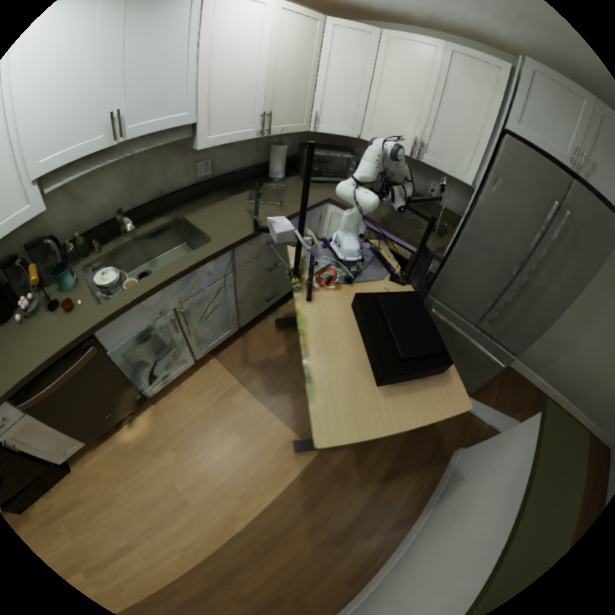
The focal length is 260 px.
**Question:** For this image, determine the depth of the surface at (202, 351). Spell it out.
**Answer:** one hundred sixty-seven centimetres

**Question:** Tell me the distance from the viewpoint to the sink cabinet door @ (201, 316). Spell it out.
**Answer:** one hundred forty-eight centimetres

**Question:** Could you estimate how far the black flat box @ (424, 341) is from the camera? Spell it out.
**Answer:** one hundred four centimetres

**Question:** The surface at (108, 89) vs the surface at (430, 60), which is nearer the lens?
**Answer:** the surface at (108, 89)

